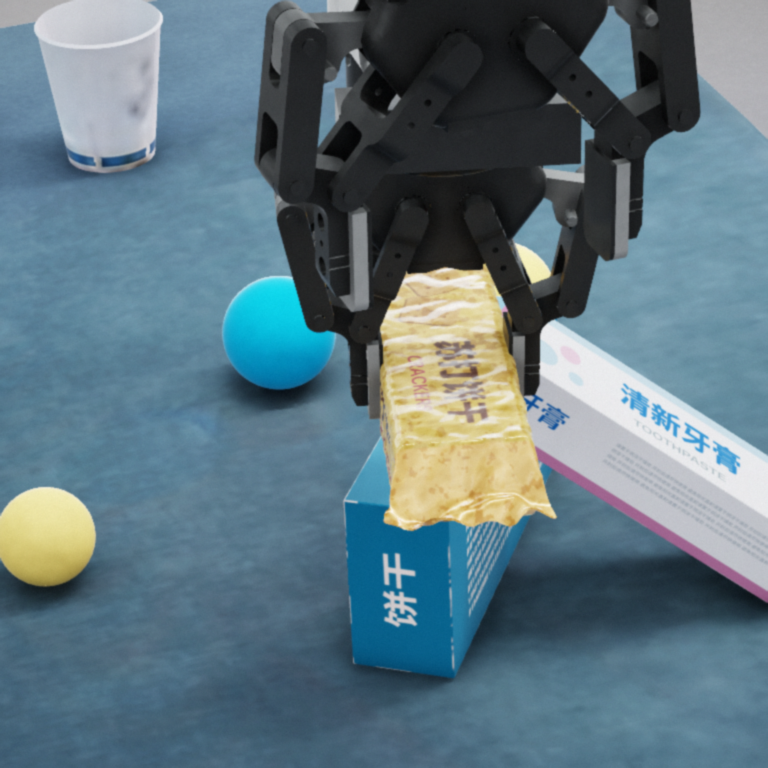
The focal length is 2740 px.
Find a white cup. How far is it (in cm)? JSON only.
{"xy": [106, 62], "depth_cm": 169.9}
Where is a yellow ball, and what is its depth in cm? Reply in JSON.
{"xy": [55, 542], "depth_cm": 131.9}
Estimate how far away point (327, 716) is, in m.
1.246
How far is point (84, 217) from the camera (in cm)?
169.4
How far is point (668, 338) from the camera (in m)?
1.532
